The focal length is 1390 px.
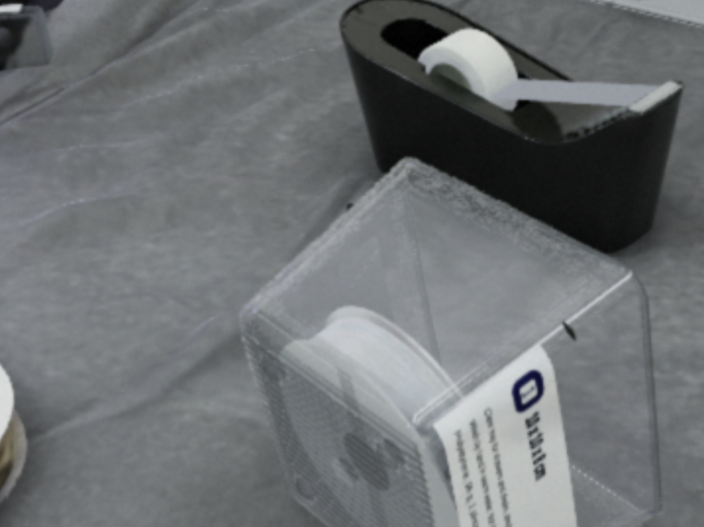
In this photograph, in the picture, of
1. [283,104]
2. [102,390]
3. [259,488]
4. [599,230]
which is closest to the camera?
[259,488]

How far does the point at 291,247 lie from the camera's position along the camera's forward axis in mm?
571

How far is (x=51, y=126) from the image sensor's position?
0.67 meters

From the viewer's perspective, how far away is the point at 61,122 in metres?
0.68

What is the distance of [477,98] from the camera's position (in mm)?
563

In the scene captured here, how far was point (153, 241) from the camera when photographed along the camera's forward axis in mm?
590

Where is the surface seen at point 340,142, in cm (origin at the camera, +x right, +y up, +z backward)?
(-0.6, 5.7, -64.7)

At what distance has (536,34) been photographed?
2.351 feet

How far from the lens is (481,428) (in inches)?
14.14

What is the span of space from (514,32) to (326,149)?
0.14 m

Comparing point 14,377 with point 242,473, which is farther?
point 14,377

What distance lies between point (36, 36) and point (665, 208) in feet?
1.08

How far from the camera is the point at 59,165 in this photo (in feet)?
2.11

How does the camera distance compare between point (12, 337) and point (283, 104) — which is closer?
point (12, 337)

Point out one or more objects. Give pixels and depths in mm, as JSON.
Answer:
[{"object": "tape roll", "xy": [485, 77], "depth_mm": 563}, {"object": "clear plastic container", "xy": [483, 467], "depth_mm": 367}]

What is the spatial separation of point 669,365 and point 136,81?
33.7 centimetres

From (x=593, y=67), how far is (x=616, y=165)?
172 millimetres

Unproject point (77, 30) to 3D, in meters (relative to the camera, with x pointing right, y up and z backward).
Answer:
(-0.148, 0.125, -0.738)
